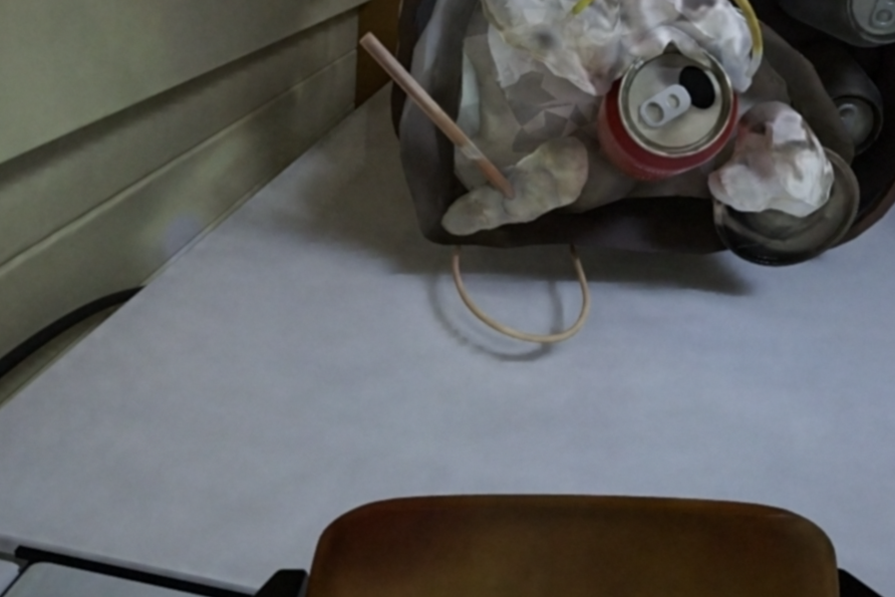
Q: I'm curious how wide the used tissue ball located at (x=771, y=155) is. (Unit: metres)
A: ~0.055 metres
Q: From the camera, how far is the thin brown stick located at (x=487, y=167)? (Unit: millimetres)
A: ~394 millimetres
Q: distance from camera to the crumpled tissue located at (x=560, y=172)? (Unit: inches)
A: ~15.5 inches
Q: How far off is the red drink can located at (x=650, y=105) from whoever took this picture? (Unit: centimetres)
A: ~35.4 centimetres
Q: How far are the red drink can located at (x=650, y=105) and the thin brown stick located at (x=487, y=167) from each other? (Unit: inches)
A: ~3.5 inches
